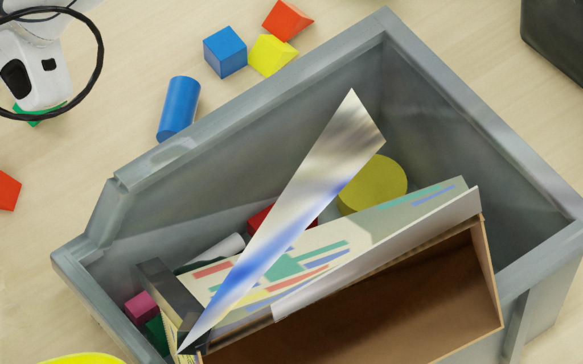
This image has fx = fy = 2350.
Query: How far do you reckon the red block at <286, 25> is from the spot at <435, 313>?
[A] 0.23 meters
[B] 0.12 meters
[C] 0.45 meters
[D] 0.06 meters
Result: [C] 0.45 meters
Query: In this picture, how far from the camera is the yellow block at <269, 61>?
[A] 1.23 meters
[B] 6.27 meters
[C] 3.65 meters
[D] 2.12 meters
Result: [D] 2.12 meters
Query: For my depth test, please say which of the spot at <435, 313> and the red block at <286, 25> is the farther object.
[A] the spot at <435, 313>
[B] the red block at <286, 25>
Result: [B] the red block at <286, 25>
Query: Tell me how far into the scene the spot at <279, 156> sits, measured from the camera.
[A] 1.98 meters
[B] 8.34 meters
[C] 17.10 meters
[D] 4.07 meters
Result: [A] 1.98 meters
Query: Tell me the distance from the viewpoint to the spot at <368, 322>.
[A] 2.59 meters
[B] 1.81 meters
Result: [B] 1.81 meters
Query: What is the Euclidean distance between the spot at <183, 352> and the yellow block at <269, 61>?
[A] 0.56 meters
[B] 2.62 meters
[C] 1.21 meters
[D] 5.64 meters
Result: [A] 0.56 meters
Query: What is the range offset of the spot at <333, 313> behind the spot at <183, 352>?
[A] 0.25 meters
[B] 0.38 meters
Result: [A] 0.25 meters
